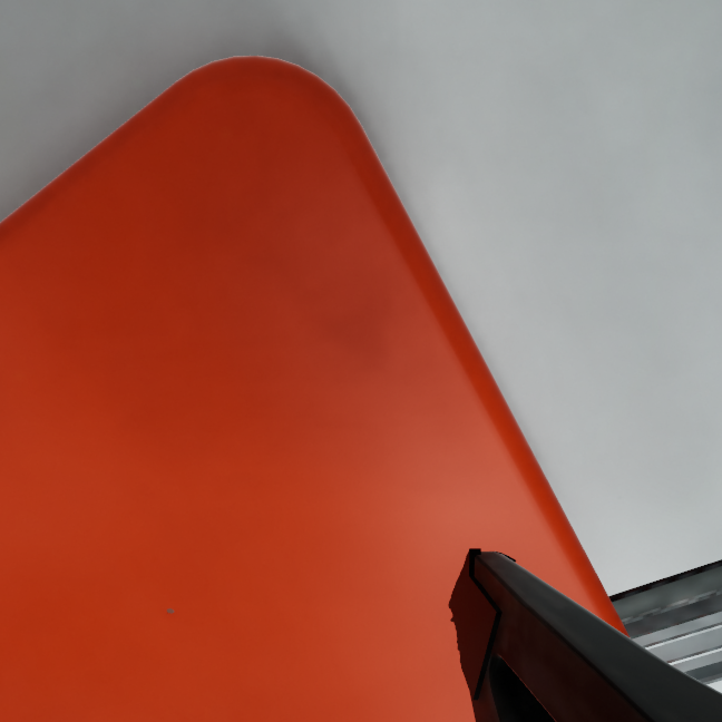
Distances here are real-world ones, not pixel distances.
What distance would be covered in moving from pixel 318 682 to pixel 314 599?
0.03 m

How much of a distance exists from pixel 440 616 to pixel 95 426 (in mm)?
95

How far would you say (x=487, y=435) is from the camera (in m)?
0.14

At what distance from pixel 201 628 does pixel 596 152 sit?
0.15 m

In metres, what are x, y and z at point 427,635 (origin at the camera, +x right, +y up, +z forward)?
(0.016, -0.070, 0.159)

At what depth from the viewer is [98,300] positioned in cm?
12.1

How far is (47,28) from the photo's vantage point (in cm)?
15.4

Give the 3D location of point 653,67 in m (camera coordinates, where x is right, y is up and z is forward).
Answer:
(0.064, 0.065, 0.172)

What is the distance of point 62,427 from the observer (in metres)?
0.13

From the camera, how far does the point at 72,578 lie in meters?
0.14

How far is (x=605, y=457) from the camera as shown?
21.0cm

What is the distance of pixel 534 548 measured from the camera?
0.496 ft

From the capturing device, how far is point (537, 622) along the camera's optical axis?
0.241ft

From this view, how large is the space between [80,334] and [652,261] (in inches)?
5.81

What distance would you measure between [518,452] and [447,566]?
0.03 m

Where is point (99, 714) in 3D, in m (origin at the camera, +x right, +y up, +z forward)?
(-0.076, -0.103, 0.164)

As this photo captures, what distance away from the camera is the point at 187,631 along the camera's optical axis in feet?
0.51
